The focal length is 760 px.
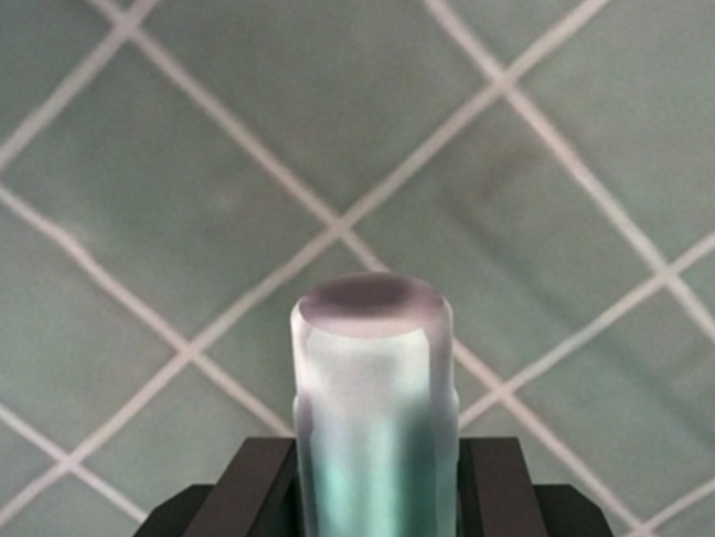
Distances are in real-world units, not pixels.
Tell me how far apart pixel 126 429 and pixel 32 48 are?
0.076 m

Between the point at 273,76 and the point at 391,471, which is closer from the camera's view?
the point at 391,471

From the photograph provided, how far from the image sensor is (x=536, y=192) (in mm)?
131

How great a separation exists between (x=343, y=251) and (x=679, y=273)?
0.062 meters

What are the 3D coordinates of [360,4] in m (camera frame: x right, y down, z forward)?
(0.000, -0.042, 0.121)

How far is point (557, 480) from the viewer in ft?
0.519

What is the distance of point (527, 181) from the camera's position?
131 millimetres

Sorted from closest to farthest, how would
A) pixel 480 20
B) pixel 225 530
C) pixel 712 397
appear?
pixel 225 530 < pixel 480 20 < pixel 712 397

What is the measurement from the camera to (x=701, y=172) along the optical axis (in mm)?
127

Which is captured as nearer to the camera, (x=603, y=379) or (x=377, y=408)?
(x=377, y=408)

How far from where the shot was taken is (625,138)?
0.126m

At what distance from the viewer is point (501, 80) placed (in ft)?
0.406

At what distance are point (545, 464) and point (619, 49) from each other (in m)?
0.085

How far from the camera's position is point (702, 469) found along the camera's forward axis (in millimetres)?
154

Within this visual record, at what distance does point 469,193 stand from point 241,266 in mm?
44

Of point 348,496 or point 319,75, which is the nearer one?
point 348,496

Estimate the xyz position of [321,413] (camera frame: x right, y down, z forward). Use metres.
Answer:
(-0.003, 0.012, 0.067)

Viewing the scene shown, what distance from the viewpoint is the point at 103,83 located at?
13.1cm

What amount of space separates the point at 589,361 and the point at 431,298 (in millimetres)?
87

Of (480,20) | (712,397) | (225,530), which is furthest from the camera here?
(712,397)

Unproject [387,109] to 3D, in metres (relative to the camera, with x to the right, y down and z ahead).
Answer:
(0.005, -0.027, 0.128)

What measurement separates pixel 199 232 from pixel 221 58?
3.2cm

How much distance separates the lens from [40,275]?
0.148 metres
